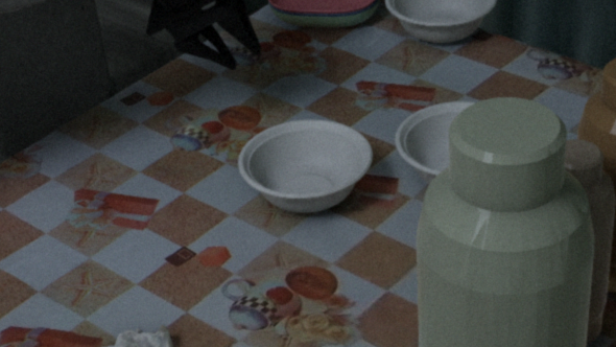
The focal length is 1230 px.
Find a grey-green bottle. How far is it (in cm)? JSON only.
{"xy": [493, 310], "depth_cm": 86.4}
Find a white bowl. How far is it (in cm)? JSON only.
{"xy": [292, 177], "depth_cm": 130.6}
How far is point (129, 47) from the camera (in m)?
2.237
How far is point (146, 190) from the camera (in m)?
1.307
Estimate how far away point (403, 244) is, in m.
1.210
